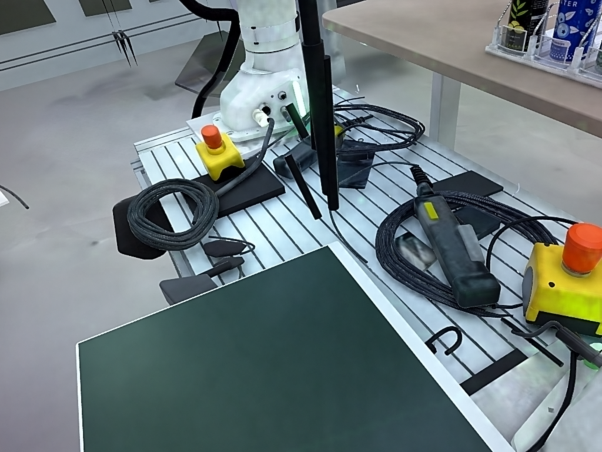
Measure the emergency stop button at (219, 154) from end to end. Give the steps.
True span: about 9.9 cm
Edge pixels: (205, 126), (231, 178)
Span in pixels = sqrt((231 - 205)^2 + (178 - 126)^2) = 58 px
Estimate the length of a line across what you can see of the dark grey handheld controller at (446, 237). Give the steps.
True span: about 5.6 cm
Edge pixels: (431, 245), (472, 226)
Span in pixels = sqrt((472 - 431)^2 + (245 - 226)^2) = 45 px
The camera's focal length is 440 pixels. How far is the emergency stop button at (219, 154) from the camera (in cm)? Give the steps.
Depth = focal length * true span / span in pixels = 440 * 9.9 / 58 = 75.1 cm
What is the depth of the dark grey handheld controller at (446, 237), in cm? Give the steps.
Depth = focal length * true span / span in pixels = 440 * 5.6 / 45 = 54.8 cm
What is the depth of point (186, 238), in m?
0.649
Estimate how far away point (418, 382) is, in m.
0.407
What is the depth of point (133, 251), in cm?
70.3
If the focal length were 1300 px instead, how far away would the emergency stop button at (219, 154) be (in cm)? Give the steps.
Depth = focal length * true span / span in pixels = 1300 * 9.9 / 58 = 221.9 cm
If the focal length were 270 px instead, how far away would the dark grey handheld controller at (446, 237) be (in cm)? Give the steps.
Depth = focal length * true span / span in pixels = 270 * 5.6 / 45 = 33.6 cm
